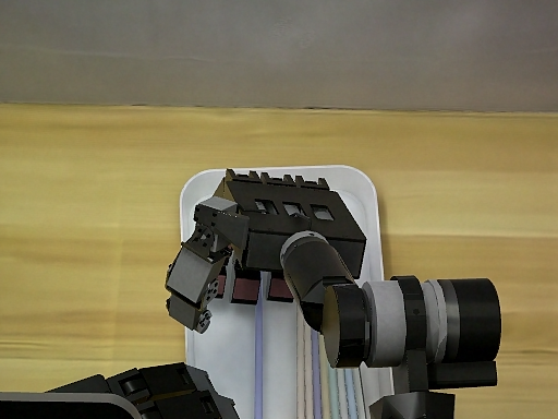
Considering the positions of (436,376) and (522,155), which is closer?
(436,376)

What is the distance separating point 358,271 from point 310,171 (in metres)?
0.286

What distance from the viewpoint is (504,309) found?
208.1 centimetres

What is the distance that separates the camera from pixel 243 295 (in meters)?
2.035

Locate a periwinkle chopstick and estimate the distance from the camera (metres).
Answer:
(258, 336), 2.047 metres

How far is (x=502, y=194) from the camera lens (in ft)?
7.010

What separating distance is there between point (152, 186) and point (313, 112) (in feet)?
0.611

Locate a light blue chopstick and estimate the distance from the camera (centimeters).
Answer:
[349, 394], 202.4 centimeters

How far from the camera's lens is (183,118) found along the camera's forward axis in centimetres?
216.0

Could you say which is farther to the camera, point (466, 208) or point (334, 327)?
point (466, 208)

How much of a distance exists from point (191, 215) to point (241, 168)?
7.2 cm

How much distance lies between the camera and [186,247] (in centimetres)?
182.4

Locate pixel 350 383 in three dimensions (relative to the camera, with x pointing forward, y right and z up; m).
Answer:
(2.029, 0.069, -0.168)

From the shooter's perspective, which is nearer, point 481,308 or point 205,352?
point 481,308

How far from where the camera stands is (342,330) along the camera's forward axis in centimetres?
163.4

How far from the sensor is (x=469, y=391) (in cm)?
204.2

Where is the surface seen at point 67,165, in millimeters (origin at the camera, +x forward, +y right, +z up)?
(2130, -215, 45)

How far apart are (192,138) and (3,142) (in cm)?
19.2

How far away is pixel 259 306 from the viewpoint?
2062mm
